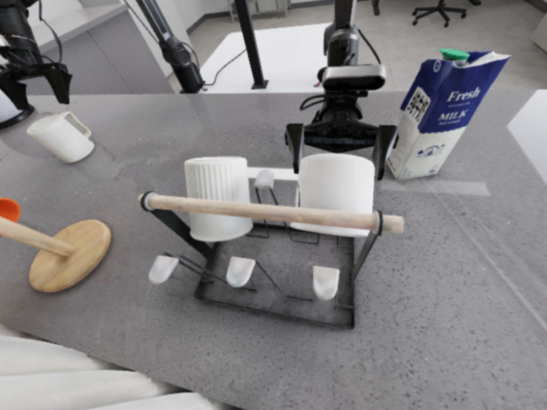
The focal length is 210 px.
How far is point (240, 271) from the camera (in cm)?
17.4
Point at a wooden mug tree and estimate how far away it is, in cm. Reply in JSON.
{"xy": [82, 240], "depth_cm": 39.4}
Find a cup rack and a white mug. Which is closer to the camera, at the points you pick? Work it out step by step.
Cup rack: pixel (240, 270), depth ~ 17.5 cm
White mug: pixel (62, 141), depth ~ 52.3 cm
Comparison: 17.5 < 52.3
Closer to the camera: cup rack
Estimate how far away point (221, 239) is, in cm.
25.3
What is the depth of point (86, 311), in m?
0.328
